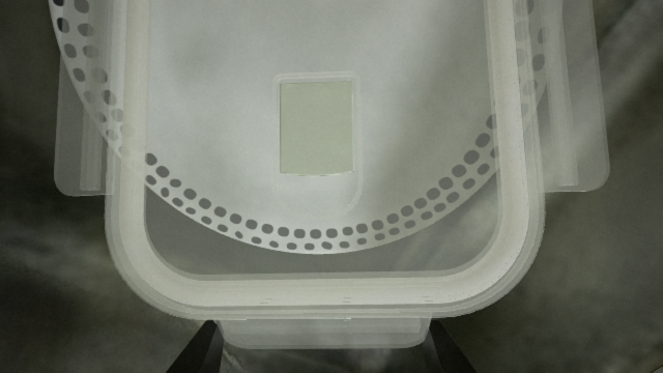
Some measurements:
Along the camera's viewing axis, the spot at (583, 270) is 6.2 in out.
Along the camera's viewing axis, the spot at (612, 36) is 6.8 in out.
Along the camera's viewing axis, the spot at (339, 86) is 4.2 in out.
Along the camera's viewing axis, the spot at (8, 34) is 8.2 in out.
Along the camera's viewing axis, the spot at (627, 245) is 5.7 in out.
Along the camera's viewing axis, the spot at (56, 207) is 10.8 in out.
